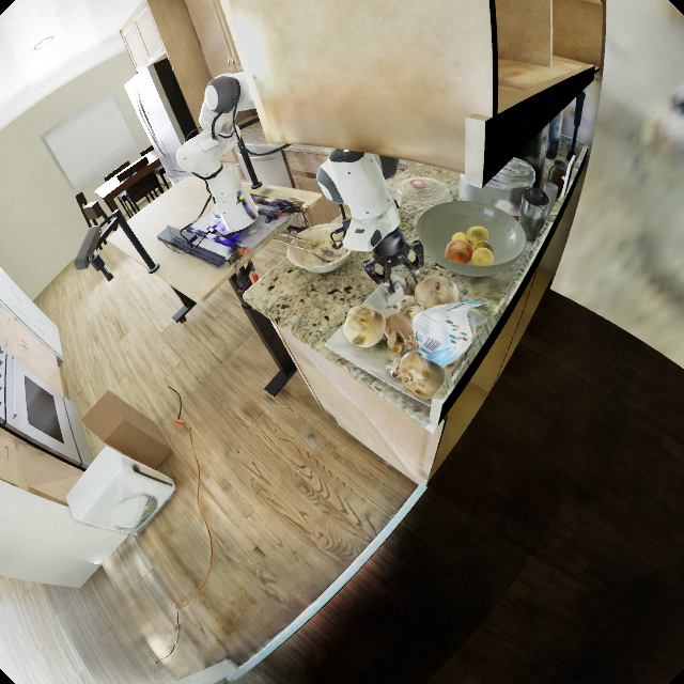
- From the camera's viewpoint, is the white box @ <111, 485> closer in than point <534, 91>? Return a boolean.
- false
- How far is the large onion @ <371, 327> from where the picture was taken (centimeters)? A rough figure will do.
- 66 centimeters
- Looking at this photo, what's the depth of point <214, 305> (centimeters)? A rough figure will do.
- 232 centimeters
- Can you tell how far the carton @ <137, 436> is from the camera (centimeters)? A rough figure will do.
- 143 centimeters
